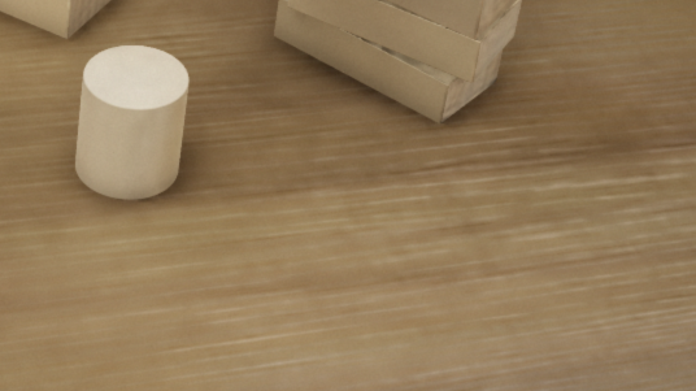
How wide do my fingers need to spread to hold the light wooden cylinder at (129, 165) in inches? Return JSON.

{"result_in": 1.1}

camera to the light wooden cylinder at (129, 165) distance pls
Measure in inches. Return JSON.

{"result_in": 27.8}

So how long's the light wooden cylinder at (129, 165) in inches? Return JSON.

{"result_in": 1.7}

